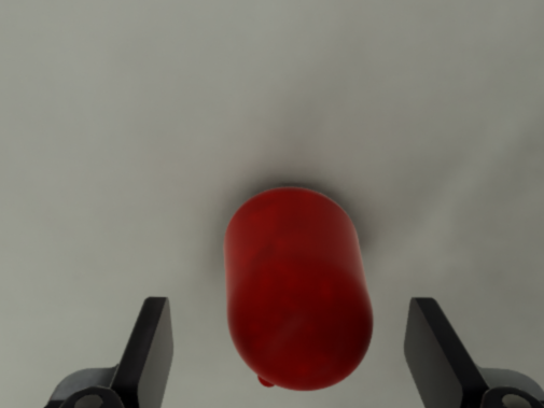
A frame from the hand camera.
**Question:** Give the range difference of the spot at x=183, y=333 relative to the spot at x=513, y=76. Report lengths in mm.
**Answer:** 51mm

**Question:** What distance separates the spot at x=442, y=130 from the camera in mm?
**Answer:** 152mm

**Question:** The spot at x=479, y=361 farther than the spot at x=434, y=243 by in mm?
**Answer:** 30mm

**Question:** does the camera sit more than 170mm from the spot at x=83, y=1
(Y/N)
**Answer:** N

